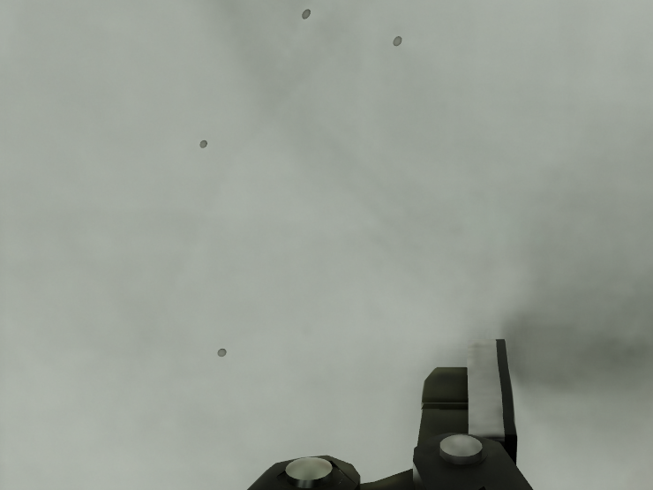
If the gripper moves 2 cm in the direction it points, is it still short of pixel x=399, y=236, or not? Yes or no? -> No
Teleop check — nudging the hand 5 cm forward, would it still be short of pixel x=132, y=488? Yes or no? -> No
Pixel x=132, y=488 is on the left or the right of the end effector? -> Left
how far is pixel x=312, y=350 in front of gripper along the direction its pointing -> Approx. 1.3 cm
